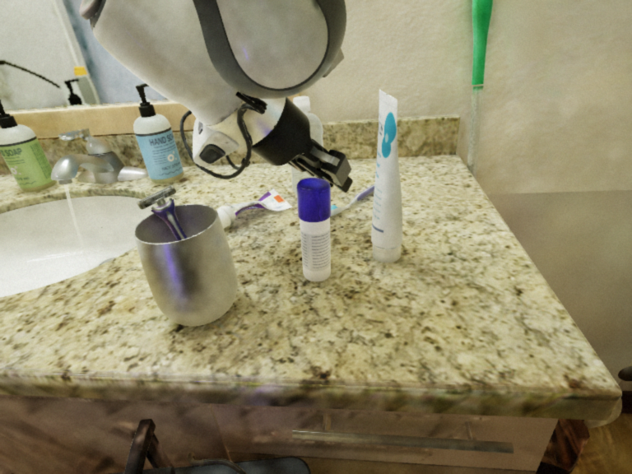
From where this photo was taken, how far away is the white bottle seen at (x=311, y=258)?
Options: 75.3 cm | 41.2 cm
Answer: 41.2 cm
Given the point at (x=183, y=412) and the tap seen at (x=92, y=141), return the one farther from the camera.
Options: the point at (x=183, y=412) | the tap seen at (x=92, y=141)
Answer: the tap seen at (x=92, y=141)
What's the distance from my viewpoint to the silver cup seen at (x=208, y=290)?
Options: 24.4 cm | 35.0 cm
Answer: 35.0 cm
